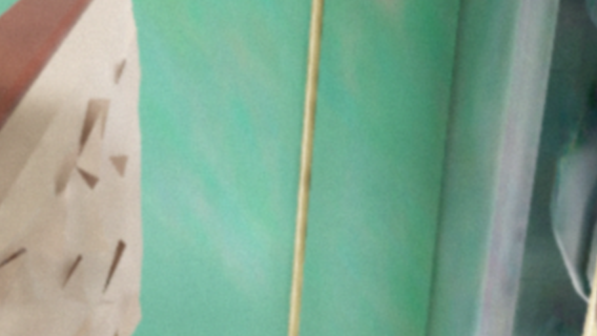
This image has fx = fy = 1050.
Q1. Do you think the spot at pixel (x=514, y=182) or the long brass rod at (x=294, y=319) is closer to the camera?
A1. the spot at pixel (x=514, y=182)

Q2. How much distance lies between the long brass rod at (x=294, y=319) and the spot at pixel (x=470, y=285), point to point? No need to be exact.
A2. approx. 7 cm

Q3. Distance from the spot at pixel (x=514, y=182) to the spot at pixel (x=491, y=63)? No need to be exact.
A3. approx. 2 cm

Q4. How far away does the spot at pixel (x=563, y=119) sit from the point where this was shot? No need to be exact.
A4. approx. 18 cm

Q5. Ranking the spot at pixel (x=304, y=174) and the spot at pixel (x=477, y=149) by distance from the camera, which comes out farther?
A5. the spot at pixel (x=304, y=174)

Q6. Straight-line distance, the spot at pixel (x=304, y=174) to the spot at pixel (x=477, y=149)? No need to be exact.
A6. approx. 5 cm

